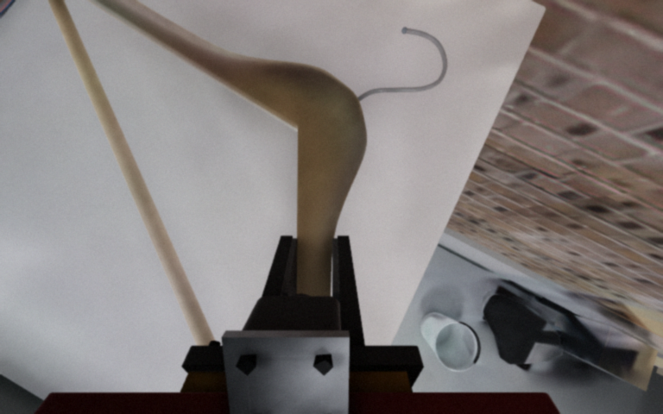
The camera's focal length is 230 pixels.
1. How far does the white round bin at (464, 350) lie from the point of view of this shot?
142.3 centimeters
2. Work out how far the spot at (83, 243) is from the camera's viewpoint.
18.8 centimeters
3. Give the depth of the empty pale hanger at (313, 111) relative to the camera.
14.6 centimeters
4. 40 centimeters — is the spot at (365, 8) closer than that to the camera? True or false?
true
